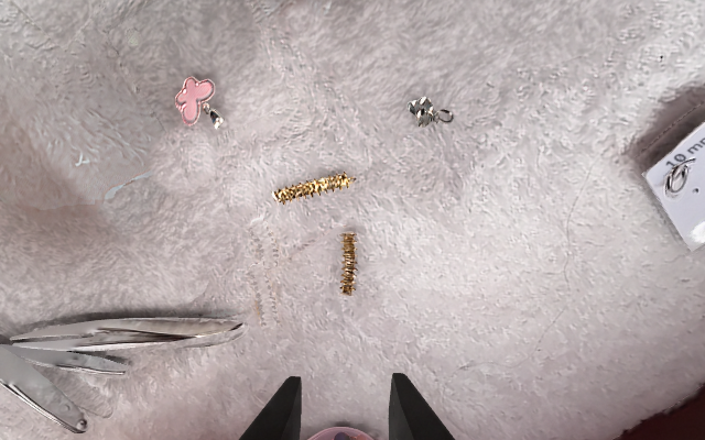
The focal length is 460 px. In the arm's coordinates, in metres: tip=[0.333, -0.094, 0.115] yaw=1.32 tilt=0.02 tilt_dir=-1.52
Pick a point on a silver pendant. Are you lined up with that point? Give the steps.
Silver pendant: at (423, 103)
Spot straight below the gripper: (352, 275)
Offset right in the image: about 0.019 m
Offset up in the image: about 0.062 m
Image right, in the arm's axes = (cos(yaw), sin(yaw)) = (cos(1.32), sin(1.32)) = (0.248, 0.969)
Image up, in the arm's axes = (-sin(yaw), cos(yaw)) = (-0.969, 0.248)
Move = offset right * image right + offset up * image up = 0.019 * (0.248, 0.969) + 0.062 * (-0.969, 0.248) = (-0.055, 0.034) m
Target = tip + move = (0.333, -0.094) + (-0.055, 0.034) = (0.278, -0.060) m
Distance to move = sqrt((-0.055)^2 + 0.034^2) = 0.065 m
Lined up (within 0.02 m)? 0.065 >= 0.02, so no
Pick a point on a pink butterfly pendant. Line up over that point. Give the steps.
Pink butterfly pendant: at (191, 85)
Spot straight below the gripper: (352, 275)
Offset right in the image: about -0.053 m
Offset up in the image: about 0.064 m
Image right, in the arm's axes = (cos(yaw), sin(yaw)) = (cos(1.32), sin(1.32)) = (0.248, 0.969)
Image up, in the arm's axes = (-sin(yaw), cos(yaw)) = (-0.969, 0.248)
Move = offset right * image right + offset up * image up = -0.053 * (0.248, 0.969) + 0.064 * (-0.969, 0.248) = (-0.075, -0.035) m
Target = tip + move = (0.333, -0.094) + (-0.075, -0.035) = (0.258, -0.129) m
Distance to move = sqrt((-0.075)^2 + (-0.035)^2) = 0.083 m
Lined up before the move (within 0.02 m)? 0.083 >= 0.02, so no
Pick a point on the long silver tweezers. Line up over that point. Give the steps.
Long silver tweezers: at (154, 329)
Spot straight below the gripper: (352, 275)
Offset right in the image: about -0.073 m
Offset up in the image: about -0.025 m
Image right, in the arm's axes = (cos(yaw), sin(yaw)) = (cos(1.32), sin(1.32)) = (0.248, 0.969)
Image up, in the arm's axes = (-sin(yaw), cos(yaw)) = (-0.969, 0.248)
Move = offset right * image right + offset up * image up = -0.073 * (0.248, 0.969) + (-0.025) * (-0.969, 0.248) = (0.006, -0.077) m
Target = tip + move = (0.333, -0.094) + (0.006, -0.077) = (0.339, -0.171) m
Distance to move = sqrt(0.006^2 + (-0.077)^2) = 0.077 m
Lined up before the move (within 0.02 m)? 0.077 >= 0.02, so no
